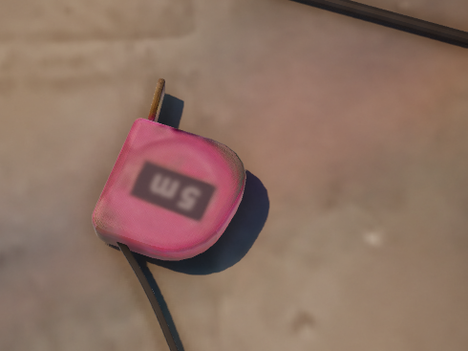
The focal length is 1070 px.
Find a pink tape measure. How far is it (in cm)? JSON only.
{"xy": [188, 193], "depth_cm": 54.5}
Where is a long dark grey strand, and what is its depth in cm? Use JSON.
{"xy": [349, 4], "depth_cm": 59.8}
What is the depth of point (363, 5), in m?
0.60
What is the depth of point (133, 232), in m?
0.54
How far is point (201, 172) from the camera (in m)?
0.55
